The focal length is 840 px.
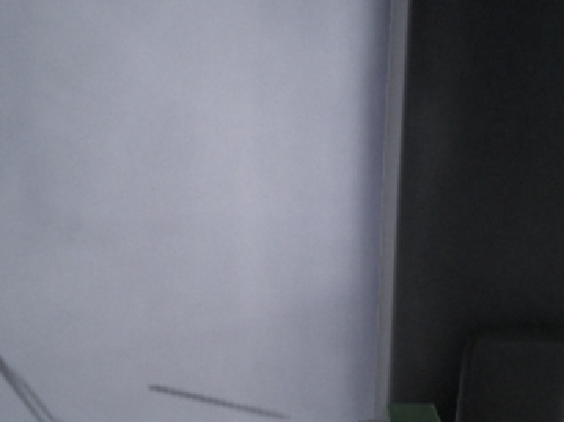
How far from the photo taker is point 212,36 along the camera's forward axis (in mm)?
97

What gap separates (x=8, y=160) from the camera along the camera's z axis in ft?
0.336

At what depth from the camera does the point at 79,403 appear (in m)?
0.117

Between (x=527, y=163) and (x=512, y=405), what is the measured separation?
2.7 centimetres

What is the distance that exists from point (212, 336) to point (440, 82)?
49 mm

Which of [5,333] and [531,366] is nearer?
[531,366]

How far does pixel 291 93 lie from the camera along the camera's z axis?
0.100 metres

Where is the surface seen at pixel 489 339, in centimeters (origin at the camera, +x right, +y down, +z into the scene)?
(2.2, 1.4, 9.1)

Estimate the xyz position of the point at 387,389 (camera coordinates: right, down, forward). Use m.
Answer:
(0.013, 0.021, 0.101)

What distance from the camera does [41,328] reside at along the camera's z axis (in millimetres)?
112

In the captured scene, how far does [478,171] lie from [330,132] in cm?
2.2

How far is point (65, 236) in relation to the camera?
107 millimetres

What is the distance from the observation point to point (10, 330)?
0.367ft

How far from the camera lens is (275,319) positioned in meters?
0.112

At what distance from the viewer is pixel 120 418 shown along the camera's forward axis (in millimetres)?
118

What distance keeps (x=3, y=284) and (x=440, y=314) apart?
5.6 cm

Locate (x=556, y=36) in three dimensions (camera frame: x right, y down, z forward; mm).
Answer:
(26, -16, 81)

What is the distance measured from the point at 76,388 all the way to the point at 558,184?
69 millimetres

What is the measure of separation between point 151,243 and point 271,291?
1.7 cm
